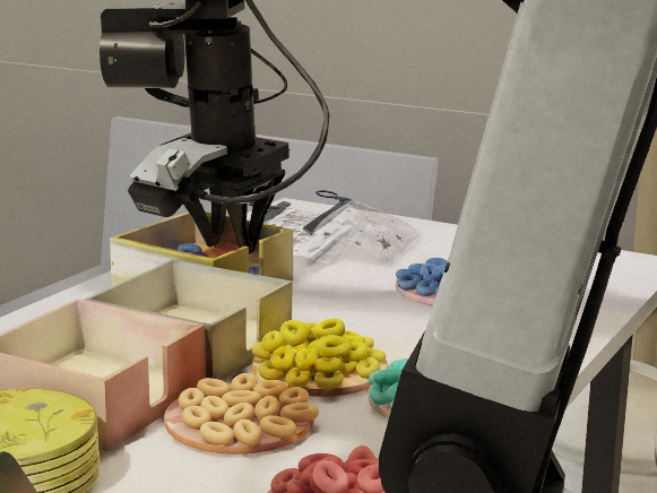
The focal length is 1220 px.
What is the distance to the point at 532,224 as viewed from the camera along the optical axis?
1.499 feet

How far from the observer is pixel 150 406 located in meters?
0.82

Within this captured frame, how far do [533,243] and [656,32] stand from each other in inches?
3.50

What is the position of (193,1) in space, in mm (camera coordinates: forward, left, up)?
(1012, 112, 203)

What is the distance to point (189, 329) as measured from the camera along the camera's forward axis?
0.87 m

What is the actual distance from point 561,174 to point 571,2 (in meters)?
0.06

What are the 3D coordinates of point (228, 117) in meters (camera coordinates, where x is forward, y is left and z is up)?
(1.056, 0.086, 0.112)

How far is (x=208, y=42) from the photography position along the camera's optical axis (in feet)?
3.38

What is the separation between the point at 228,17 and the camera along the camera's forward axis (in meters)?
1.02

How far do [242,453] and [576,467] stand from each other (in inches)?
62.69

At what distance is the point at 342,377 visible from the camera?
875mm

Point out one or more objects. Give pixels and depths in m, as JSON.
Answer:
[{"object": "yellow ring", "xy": [327, 385], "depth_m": 0.865}, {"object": "grey box", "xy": [241, 312], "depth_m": 0.904}, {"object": "yellow green coaster", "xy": [53, 470], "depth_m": 0.707}, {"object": "clear star zip pouch", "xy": [344, 216], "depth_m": 1.216}, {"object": "pink ring", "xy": [319, 474], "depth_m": 0.688}]

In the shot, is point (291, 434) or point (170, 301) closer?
point (291, 434)

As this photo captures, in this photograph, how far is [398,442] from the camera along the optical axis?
0.49 meters

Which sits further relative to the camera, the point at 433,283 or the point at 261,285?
the point at 433,283

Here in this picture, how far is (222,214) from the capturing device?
1.14 m

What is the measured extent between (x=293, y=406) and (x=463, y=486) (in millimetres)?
361

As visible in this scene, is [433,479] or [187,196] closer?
[433,479]
